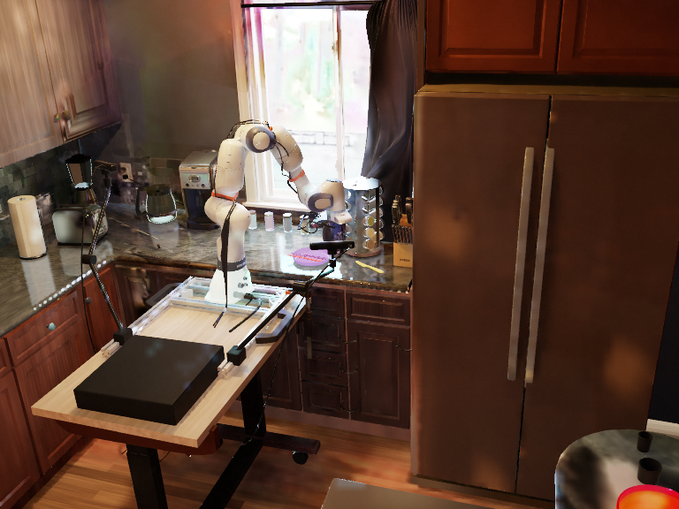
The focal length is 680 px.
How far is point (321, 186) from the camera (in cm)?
289.1
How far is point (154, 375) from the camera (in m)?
2.240
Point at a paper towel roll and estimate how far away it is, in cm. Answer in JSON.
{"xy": [30, 223], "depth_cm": 323.6}
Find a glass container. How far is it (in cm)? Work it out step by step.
Position in the image: (159, 210)
Edges: (135, 205), (175, 205)
Apparent size = 175 − 135 = 40 px
True size ≈ 22.5 cm
Depth = focal length × true size / apparent size = 680 × 22.5 / 40 = 382.5 cm
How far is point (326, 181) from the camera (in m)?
2.894
